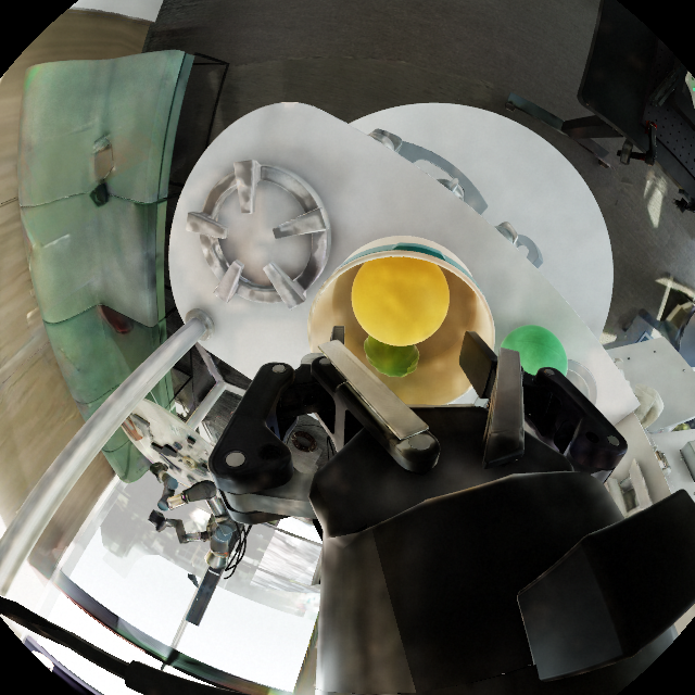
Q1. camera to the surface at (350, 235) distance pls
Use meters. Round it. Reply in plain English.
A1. It's about 0.24 metres away.

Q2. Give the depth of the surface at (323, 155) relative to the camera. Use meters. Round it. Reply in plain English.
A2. About 0.21 metres.

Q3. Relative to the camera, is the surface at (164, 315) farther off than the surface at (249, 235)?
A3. Yes.

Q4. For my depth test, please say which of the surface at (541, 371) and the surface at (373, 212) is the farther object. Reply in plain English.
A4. The surface at (373, 212) is further.

